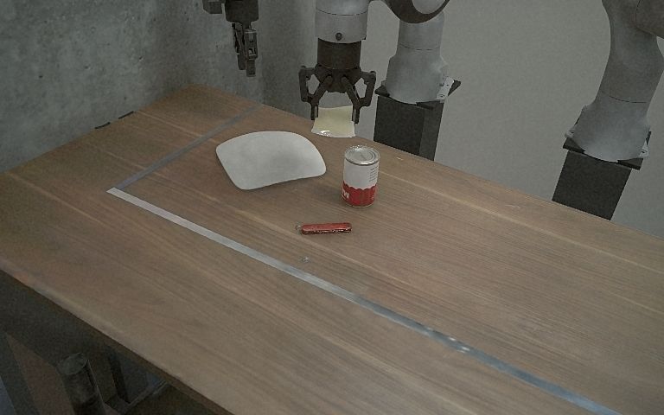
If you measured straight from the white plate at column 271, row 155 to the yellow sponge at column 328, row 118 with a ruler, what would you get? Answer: 0.188m
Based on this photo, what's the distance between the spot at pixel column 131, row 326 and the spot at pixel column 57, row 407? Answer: 0.222m
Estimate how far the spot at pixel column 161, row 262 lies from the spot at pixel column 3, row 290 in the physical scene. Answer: Looks like 0.536m.
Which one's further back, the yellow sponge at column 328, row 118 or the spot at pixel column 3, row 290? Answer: The spot at pixel column 3, row 290 sits farther back.
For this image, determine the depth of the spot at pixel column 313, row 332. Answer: Roughly 0.844m.
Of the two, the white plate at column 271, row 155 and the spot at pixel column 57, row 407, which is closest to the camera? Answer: That would be the spot at pixel column 57, row 407.
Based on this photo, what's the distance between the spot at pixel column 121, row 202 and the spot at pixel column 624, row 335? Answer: I get 0.894m.
